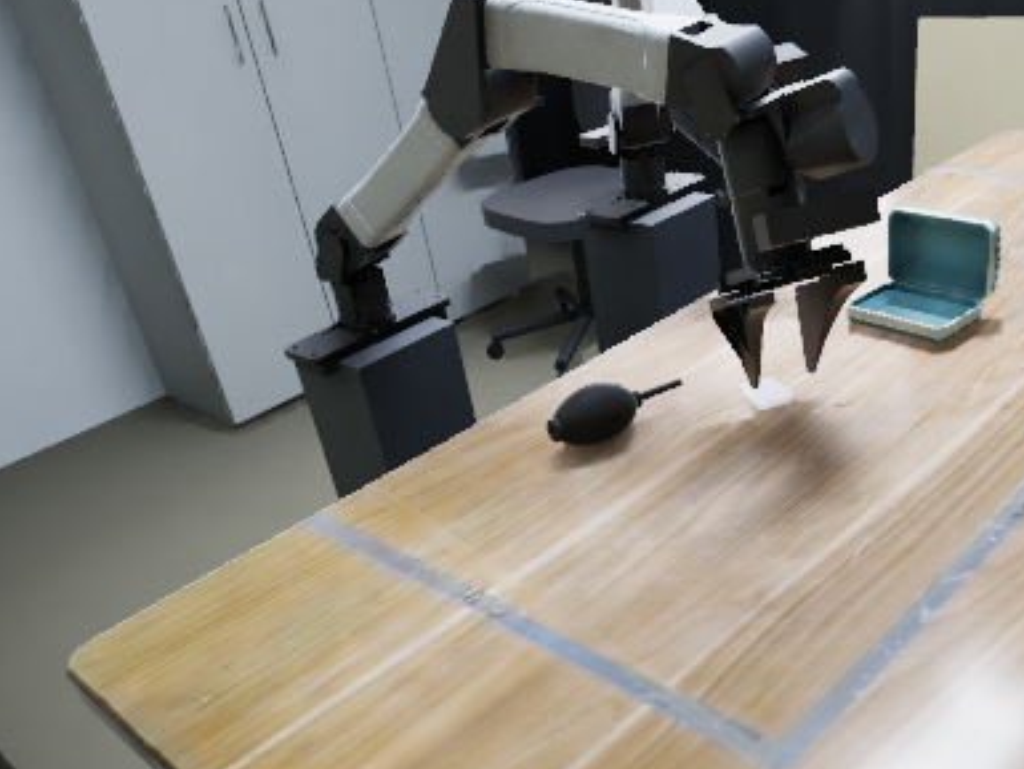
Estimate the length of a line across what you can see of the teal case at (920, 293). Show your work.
True size ≈ 12.6 cm
Edge pixels: (910, 337), (941, 213)
Size in the image = sqrt((941 - 910)^2 + (337 - 213)^2) = 128 px
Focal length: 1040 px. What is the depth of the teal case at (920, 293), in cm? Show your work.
Depth = focal length * true size / size in the image = 1040 * 12.6 / 128 = 102.4 cm
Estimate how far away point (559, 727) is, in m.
0.639
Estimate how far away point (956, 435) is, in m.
0.863
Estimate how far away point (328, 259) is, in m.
1.139
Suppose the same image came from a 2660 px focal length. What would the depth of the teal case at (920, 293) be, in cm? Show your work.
Depth = focal length * true size / size in the image = 2660 * 12.6 / 128 = 261.8 cm
